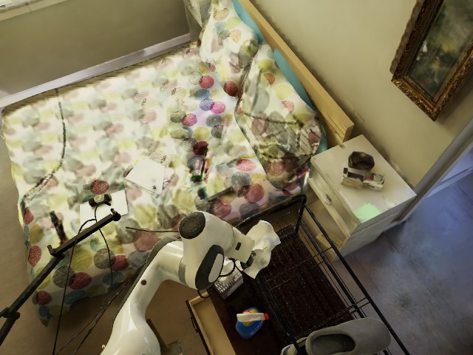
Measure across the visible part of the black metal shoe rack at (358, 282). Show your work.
True size ~ 34.6 cm
Edges: (274, 321), (352, 270)
Size in pixels = sqrt((352 - 274)**2 + (321 - 270)**2) = 93 px
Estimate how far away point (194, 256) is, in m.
0.764
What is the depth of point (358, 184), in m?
1.745
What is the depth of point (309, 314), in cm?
138.6
